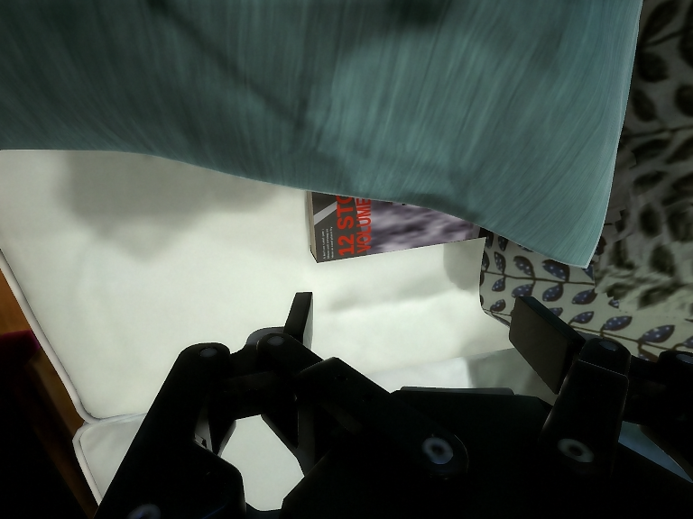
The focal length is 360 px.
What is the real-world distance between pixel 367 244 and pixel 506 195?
0.138 meters

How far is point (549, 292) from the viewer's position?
0.266 m

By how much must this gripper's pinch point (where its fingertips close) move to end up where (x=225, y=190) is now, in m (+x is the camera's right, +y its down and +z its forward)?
(-0.120, -0.072, 0.102)

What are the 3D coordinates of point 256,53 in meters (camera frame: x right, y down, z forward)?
(-0.030, -0.068, 0.118)

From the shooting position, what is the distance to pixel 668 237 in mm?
194

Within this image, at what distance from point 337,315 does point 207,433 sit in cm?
27.1

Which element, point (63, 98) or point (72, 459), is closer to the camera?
point (63, 98)

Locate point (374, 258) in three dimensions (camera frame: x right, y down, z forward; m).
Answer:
(0.026, -0.001, 0.334)

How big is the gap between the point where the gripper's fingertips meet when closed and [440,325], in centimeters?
25.3

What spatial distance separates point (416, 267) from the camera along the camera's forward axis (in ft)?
1.156

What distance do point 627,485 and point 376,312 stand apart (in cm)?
30.0

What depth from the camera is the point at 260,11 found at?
0.110 m

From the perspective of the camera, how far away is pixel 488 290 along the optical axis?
0.302 meters

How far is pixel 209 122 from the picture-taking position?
0.463 feet

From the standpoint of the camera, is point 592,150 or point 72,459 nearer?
point 592,150

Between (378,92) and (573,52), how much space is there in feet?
0.227

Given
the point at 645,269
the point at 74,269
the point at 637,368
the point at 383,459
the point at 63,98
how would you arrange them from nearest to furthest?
the point at 383,459, the point at 637,368, the point at 63,98, the point at 645,269, the point at 74,269

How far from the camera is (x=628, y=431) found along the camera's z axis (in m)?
0.339

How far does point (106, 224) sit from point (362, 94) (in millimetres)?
229

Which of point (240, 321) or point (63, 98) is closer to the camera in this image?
point (63, 98)

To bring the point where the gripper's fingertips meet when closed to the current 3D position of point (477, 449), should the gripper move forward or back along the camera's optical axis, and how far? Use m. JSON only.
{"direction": "back", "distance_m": 0.093}

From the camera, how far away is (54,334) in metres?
0.313

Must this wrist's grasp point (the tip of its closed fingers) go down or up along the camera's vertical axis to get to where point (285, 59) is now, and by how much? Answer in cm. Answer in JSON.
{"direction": "up", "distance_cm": 8.6}

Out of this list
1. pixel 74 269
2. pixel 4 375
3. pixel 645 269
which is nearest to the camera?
pixel 645 269

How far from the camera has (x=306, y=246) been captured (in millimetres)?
308

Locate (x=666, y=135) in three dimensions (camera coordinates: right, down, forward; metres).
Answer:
(0.162, -0.063, 0.182)

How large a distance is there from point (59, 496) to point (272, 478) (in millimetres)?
746
